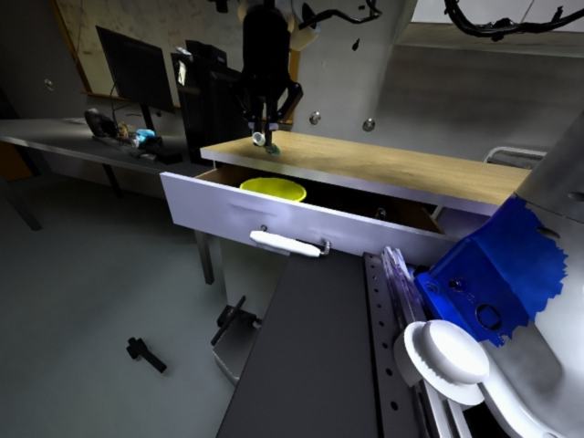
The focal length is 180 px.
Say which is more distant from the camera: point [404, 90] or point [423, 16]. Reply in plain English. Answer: Point [404, 90] sits farther back.
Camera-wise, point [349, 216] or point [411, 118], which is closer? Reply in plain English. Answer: point [349, 216]
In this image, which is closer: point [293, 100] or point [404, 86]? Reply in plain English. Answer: Point [293, 100] is closest.
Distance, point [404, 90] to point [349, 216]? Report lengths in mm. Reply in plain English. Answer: I'd say 1205 mm.
